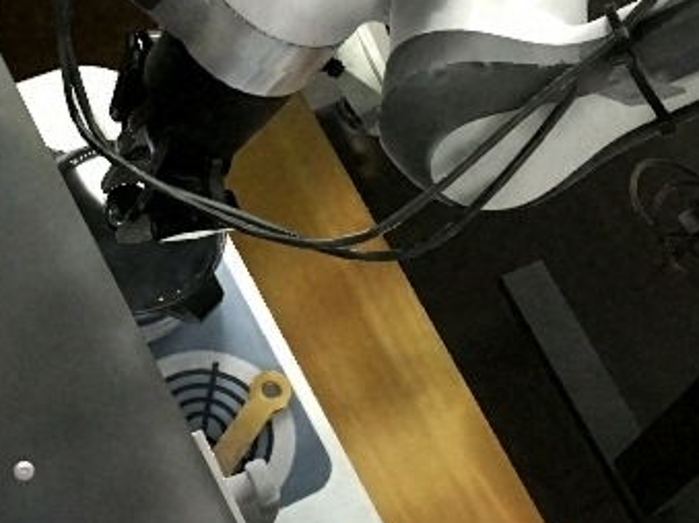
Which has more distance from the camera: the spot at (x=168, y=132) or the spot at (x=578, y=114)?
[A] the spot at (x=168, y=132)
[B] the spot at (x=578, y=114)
[A]
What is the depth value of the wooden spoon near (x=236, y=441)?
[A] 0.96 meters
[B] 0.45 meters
[A]
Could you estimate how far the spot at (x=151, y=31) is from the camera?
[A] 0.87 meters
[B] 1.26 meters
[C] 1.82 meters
[A]
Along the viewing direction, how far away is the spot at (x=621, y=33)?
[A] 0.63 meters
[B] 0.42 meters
[A]
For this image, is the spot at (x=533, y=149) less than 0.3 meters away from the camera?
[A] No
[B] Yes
[A]
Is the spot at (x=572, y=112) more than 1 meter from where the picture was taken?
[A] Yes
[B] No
[B]
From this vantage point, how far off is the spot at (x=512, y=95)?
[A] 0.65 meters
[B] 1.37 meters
[A]
